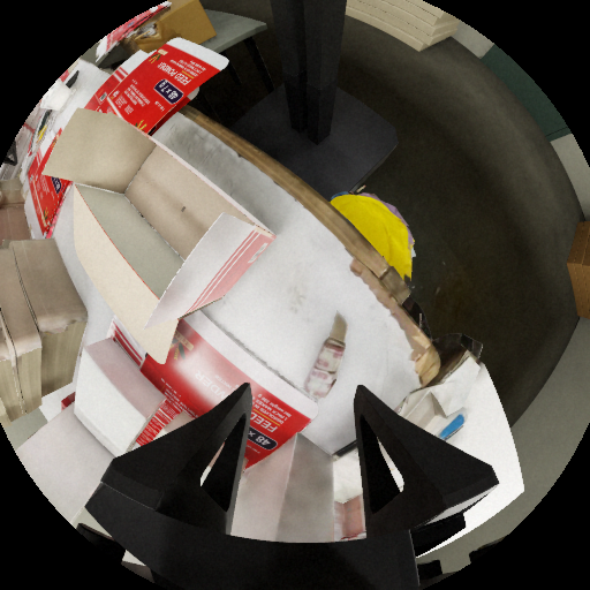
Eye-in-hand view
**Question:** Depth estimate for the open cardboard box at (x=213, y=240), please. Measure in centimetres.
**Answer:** It's about 10.1 cm away.

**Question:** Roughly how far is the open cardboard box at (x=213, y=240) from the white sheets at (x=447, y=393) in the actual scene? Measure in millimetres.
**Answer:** About 341 mm.

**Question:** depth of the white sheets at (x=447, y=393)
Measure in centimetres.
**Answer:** Its depth is about 24.3 cm.

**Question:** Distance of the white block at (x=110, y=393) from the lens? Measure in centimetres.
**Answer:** I'd say 19.7 cm.

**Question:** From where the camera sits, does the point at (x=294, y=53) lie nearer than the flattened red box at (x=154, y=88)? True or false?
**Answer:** False.

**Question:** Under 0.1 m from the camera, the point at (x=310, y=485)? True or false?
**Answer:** False.

